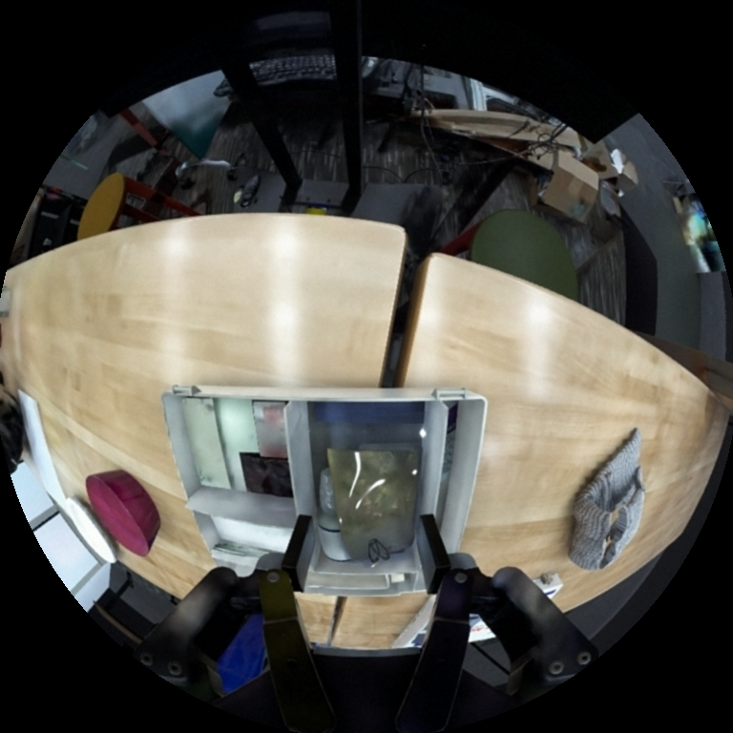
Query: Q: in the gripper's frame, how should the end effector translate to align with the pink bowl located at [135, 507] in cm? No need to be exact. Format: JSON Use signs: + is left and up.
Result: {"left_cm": 25, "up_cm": -8}
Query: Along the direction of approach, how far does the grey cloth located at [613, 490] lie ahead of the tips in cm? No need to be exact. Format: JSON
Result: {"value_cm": 6}
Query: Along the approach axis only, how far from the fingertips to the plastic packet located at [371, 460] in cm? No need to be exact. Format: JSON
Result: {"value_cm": 5}
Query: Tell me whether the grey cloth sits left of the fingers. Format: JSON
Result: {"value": false}
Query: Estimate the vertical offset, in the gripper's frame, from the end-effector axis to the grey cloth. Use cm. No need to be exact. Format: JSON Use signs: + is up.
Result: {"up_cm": -7}
